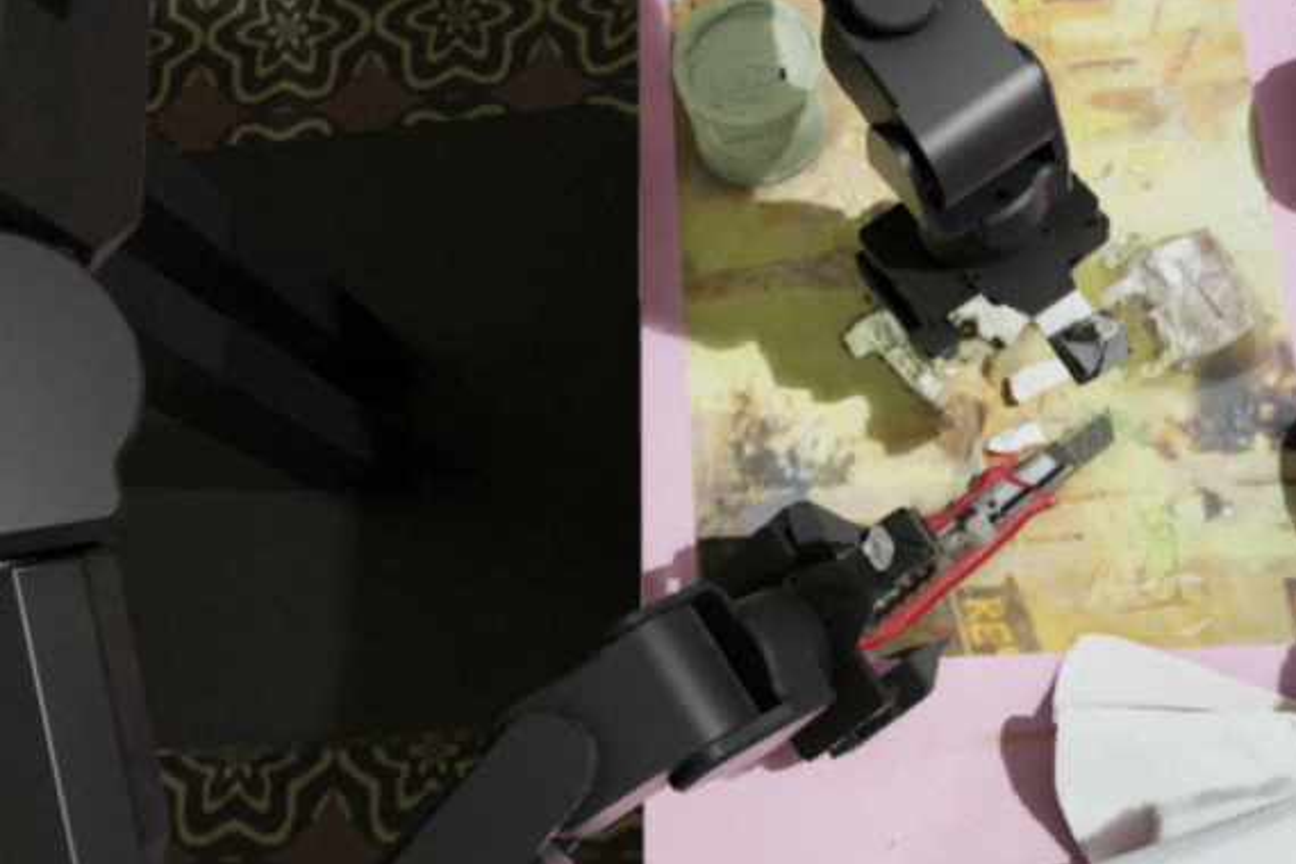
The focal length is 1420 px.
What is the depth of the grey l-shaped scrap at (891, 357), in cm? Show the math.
Actual size: about 5.3 cm
Edge pixels: (861, 320), (919, 393)
Size in pixels = sqrt((919 - 861)^2 + (393 - 320)^2) = 93 px
Distance = focal length * actual size / size in pixels = 1420 * 5.3 / 93 = 80.9 cm
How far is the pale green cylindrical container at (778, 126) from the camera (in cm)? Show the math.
Actual size: about 7.4 cm
Edge pixels: (689, 111), (820, 65)
Size in pixels = sqrt((820 - 689)^2 + (111 - 65)^2) = 139 px
Distance = focal length * actual size / size in pixels = 1420 * 7.4 / 139 = 75.6 cm
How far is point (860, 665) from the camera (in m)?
0.650
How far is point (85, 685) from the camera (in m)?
0.562
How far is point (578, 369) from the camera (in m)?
1.346
